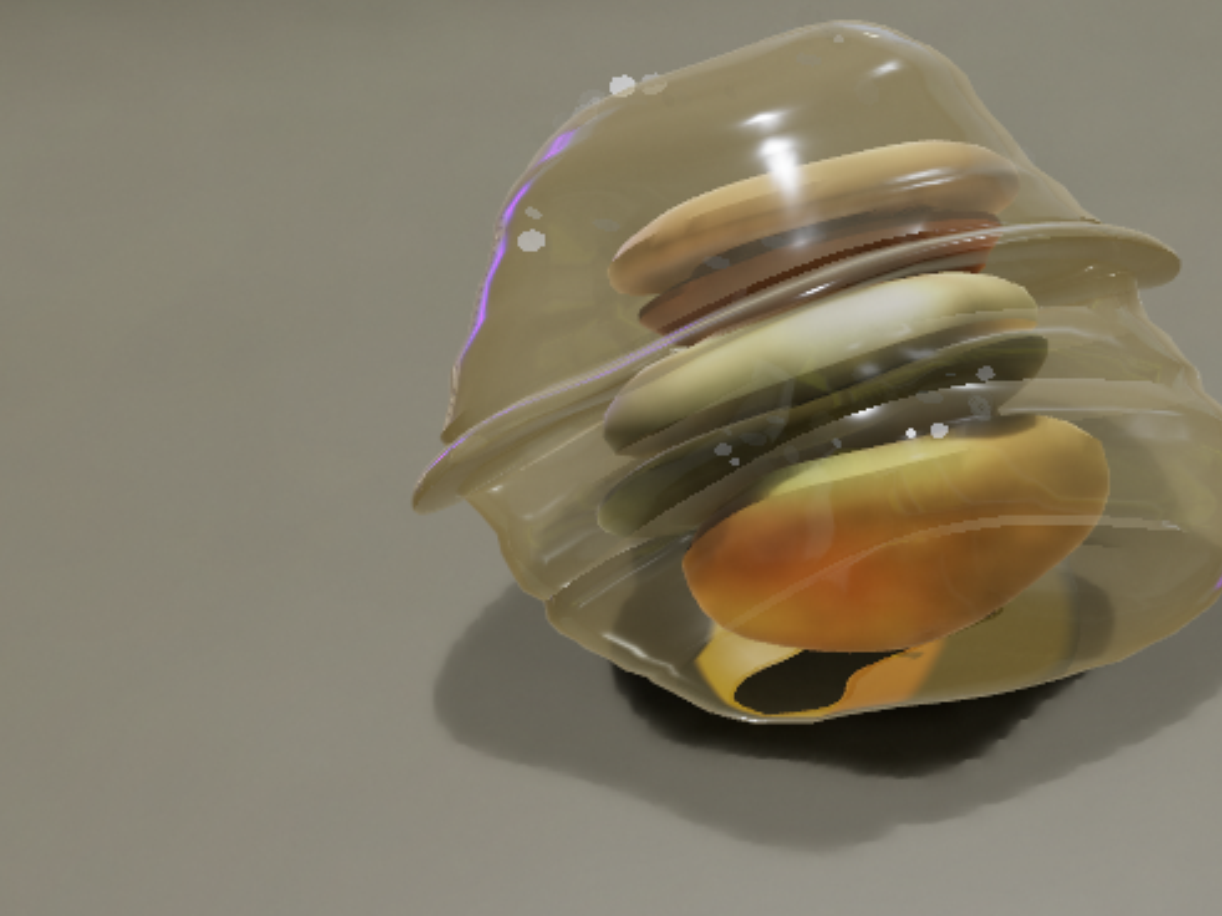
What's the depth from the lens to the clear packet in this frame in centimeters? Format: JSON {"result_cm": 21.5}
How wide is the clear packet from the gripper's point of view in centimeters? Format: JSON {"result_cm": 4.5}
